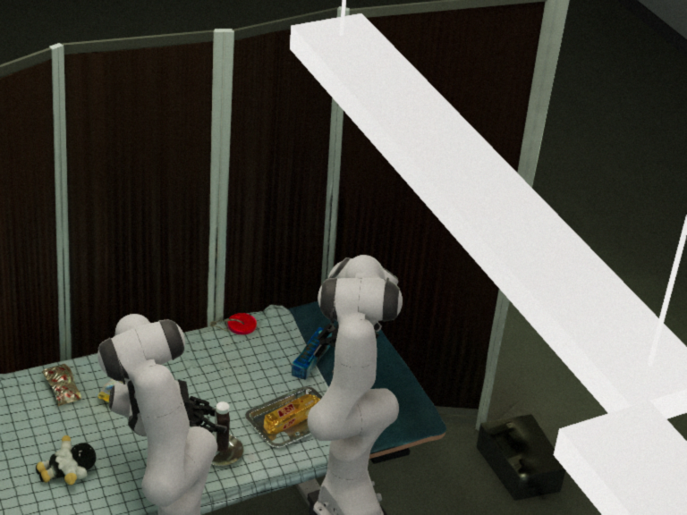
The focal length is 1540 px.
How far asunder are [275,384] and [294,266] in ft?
1.694

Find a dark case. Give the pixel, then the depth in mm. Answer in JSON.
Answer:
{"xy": [504, 451], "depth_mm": 5432}

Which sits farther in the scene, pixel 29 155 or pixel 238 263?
pixel 238 263

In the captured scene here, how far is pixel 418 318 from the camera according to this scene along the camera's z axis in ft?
17.667

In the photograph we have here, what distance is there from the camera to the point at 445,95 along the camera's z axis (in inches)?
189.98

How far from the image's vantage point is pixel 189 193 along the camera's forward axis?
4.657 metres

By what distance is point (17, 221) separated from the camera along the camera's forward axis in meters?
4.455

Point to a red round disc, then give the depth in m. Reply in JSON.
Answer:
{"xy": [245, 325], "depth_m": 4.906}

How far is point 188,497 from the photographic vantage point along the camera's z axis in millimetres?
3970

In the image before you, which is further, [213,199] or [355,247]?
[355,247]

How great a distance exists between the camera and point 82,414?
179.15 inches

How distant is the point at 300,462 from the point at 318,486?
3.017 feet

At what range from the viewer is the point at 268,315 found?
4.971 metres

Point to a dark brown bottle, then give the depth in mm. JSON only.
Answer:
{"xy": [222, 441], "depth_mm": 4400}

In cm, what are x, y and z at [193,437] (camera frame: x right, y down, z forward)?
(-38.4, 46.1, 393.9)

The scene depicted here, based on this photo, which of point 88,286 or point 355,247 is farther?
point 355,247

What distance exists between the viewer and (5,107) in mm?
4199

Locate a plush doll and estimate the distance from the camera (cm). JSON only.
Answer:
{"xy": [72, 468], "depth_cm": 430.6}

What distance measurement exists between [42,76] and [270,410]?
3.939ft

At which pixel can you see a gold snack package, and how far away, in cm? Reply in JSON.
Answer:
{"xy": [286, 419], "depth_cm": 454.6}

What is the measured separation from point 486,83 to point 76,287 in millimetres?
1432

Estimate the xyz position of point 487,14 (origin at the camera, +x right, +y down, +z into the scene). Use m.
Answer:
(0.438, -0.741, 4.692)
